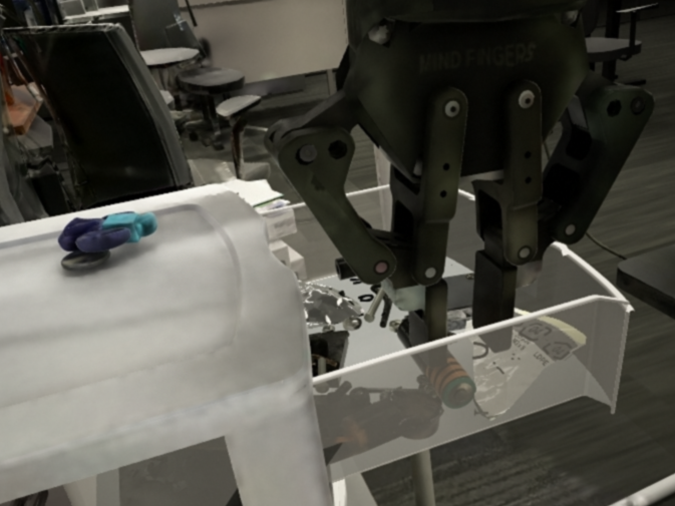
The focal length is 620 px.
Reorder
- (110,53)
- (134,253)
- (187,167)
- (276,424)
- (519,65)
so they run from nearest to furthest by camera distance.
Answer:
(276,424), (519,65), (134,253), (110,53), (187,167)

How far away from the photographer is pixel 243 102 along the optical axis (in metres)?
1.940

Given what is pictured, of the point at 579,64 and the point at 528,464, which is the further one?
the point at 528,464

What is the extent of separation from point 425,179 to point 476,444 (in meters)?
1.439

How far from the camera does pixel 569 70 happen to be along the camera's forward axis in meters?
0.199

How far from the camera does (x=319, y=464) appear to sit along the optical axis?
17.8cm

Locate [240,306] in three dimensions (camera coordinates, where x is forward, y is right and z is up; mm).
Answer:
(200, -31, -17)

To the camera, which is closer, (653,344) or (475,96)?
(475,96)

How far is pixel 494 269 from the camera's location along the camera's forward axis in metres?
0.230

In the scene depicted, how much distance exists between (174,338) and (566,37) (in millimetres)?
155

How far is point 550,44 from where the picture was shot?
0.194 meters

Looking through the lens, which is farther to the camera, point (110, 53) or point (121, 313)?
point (110, 53)

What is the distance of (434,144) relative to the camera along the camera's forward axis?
0.622ft

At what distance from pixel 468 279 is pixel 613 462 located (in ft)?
4.405

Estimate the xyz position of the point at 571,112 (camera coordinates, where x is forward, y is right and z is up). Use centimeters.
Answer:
(22.1, 8.5, 5.1)

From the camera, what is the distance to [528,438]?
59.24 inches

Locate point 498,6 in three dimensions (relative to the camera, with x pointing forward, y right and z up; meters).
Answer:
(0.158, 0.041, 0.063)

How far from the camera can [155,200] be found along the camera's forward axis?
303mm

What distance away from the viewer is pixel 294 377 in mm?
163

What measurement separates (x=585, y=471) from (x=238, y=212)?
137.5 centimetres

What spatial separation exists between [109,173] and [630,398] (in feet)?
5.160

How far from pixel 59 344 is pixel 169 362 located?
4.2 centimetres

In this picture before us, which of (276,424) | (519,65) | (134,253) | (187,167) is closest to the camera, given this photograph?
(276,424)
